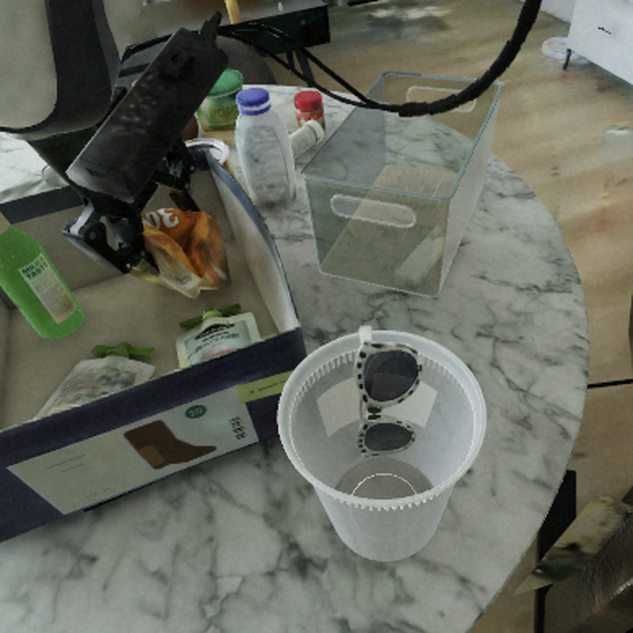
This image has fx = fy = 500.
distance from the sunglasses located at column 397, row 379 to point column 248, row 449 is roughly 0.175 m
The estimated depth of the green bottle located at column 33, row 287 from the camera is 0.502 m.
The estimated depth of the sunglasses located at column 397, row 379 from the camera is 0.318 m.
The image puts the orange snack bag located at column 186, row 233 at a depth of 0.524 m.
